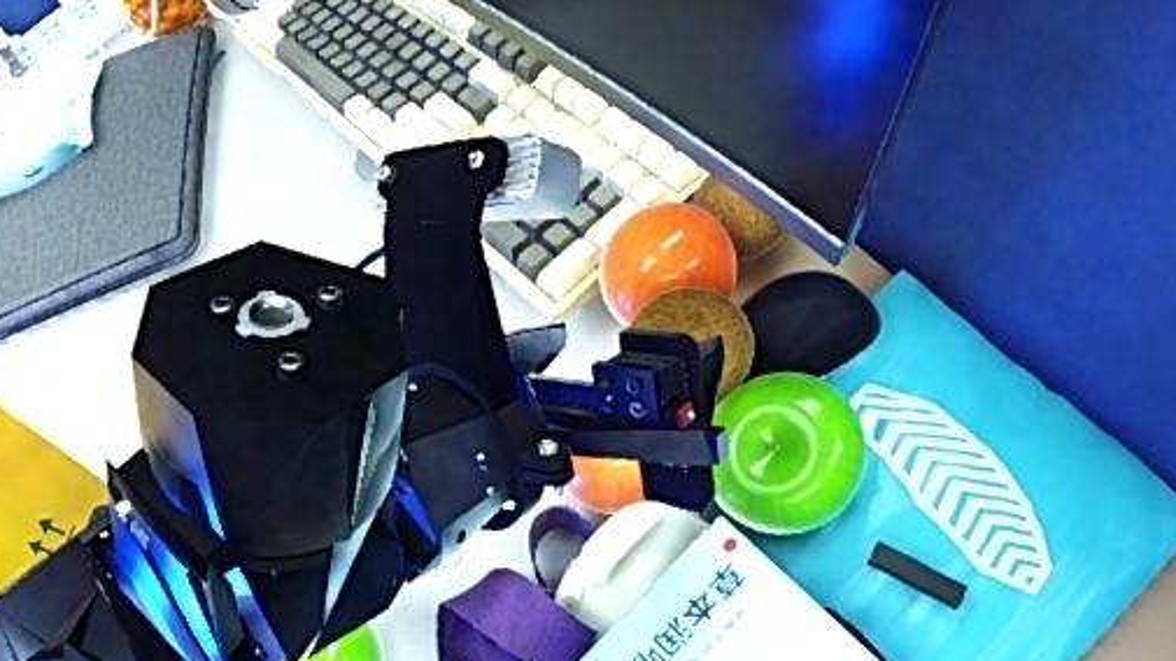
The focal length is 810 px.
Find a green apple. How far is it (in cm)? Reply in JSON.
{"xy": [823, 459], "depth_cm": 36.4}
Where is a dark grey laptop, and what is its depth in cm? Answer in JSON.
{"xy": [17, 252], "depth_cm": 49.3}
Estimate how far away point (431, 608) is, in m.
0.440
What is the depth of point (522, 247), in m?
0.472
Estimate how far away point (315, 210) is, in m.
0.538
